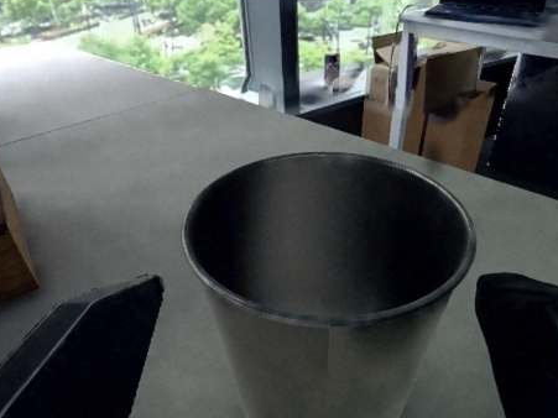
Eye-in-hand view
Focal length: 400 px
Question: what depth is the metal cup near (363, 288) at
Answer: 0.126 m

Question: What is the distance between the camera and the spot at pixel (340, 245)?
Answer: 0.123 m

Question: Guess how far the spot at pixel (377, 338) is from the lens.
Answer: 0.066 m

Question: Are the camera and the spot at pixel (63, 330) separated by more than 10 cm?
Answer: no

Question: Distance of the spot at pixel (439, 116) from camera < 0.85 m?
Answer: no

